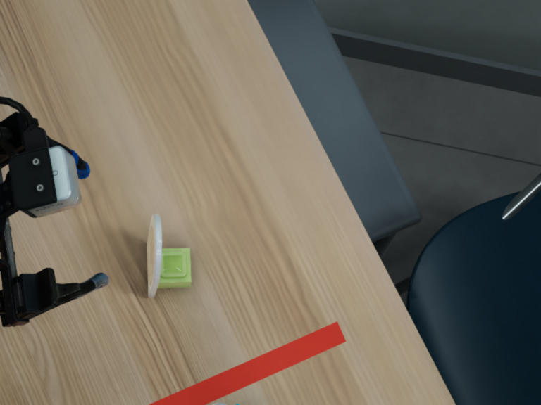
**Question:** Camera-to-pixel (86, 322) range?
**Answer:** 1.17 meters.

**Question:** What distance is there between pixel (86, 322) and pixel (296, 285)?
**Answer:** 0.19 meters.

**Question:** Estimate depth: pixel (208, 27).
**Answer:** 1.27 meters.

